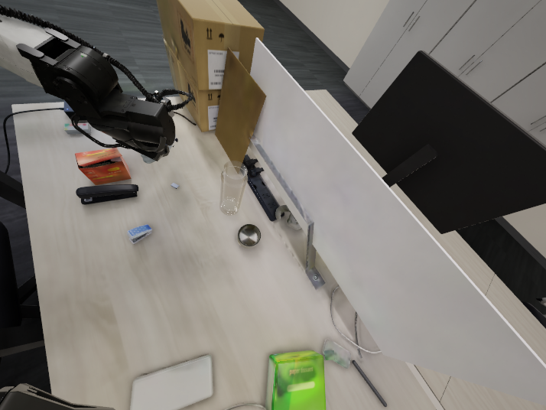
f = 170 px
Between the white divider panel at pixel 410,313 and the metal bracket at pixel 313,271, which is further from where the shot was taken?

The metal bracket lies farther out.

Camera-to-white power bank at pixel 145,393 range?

34.6 centimeters.

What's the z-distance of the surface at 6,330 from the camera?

The surface at 6,330 sits about 37.5 centimeters away.

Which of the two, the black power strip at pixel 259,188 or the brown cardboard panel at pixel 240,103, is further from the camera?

The black power strip is deeper.

